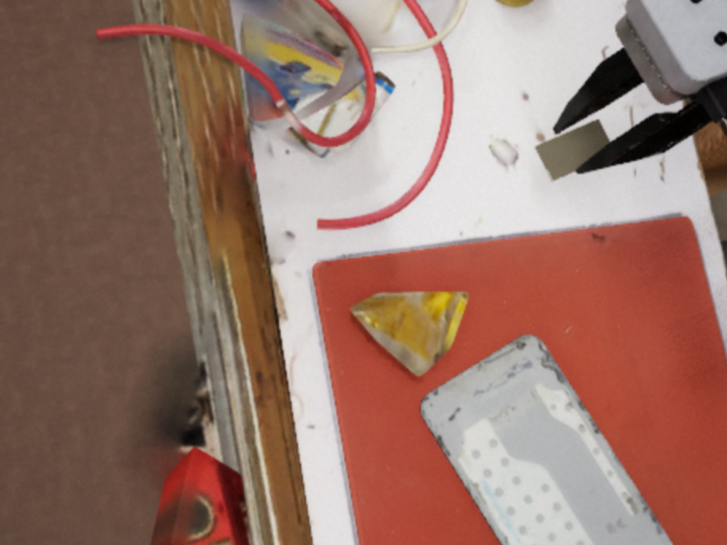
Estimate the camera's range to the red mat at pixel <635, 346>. 60.0 cm.
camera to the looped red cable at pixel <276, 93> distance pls 58.0 cm.
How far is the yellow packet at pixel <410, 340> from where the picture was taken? 57.1 cm.
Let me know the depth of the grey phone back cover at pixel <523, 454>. 57.3 cm.
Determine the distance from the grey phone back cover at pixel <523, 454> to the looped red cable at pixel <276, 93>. 21.2 cm.
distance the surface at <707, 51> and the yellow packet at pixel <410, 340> 19.3 cm.
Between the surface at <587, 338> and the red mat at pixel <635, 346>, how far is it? 2.5 cm.
